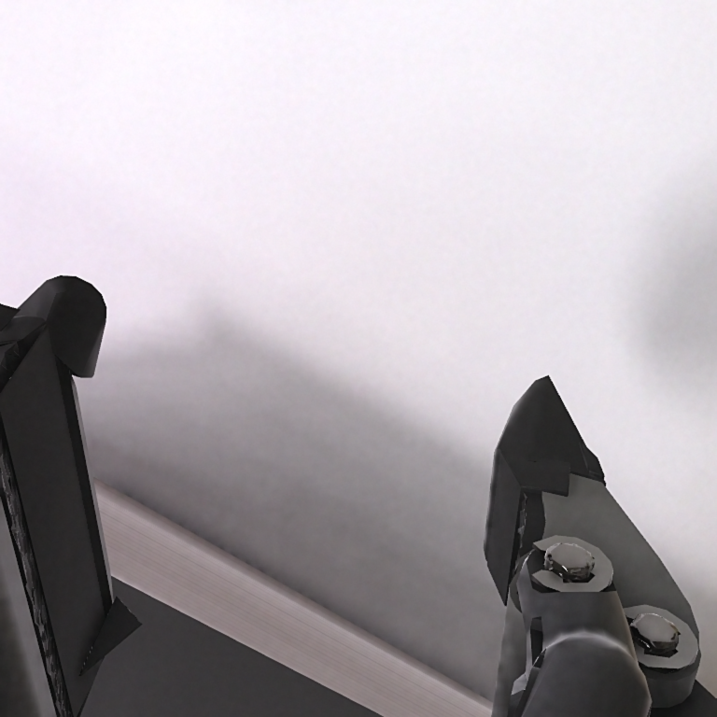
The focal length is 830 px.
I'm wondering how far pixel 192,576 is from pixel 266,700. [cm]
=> Roughly 4.0 centimetres
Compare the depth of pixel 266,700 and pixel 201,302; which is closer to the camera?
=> Pixel 266,700
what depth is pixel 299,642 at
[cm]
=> Roughly 21.2 centimetres
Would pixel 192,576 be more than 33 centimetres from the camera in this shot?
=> No
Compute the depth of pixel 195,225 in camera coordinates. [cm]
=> Roughly 23.6 centimetres
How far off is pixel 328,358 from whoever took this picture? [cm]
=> Roughly 24.2 centimetres
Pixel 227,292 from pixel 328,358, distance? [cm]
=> Roughly 3.4 centimetres
